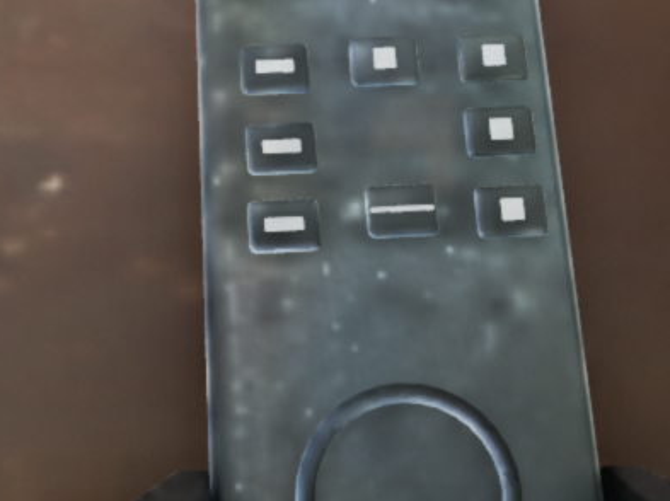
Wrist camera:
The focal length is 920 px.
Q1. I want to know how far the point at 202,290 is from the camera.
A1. Approx. 15.0 cm.

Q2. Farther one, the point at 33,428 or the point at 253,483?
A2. The point at 33,428.

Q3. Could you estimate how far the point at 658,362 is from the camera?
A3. Approx. 15.3 cm.

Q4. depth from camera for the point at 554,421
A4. Approx. 10.0 cm.

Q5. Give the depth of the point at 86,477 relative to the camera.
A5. Approx. 14.0 cm.

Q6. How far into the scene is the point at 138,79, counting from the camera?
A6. Approx. 15.9 cm.

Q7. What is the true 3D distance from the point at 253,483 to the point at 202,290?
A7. Approx. 5.9 cm.

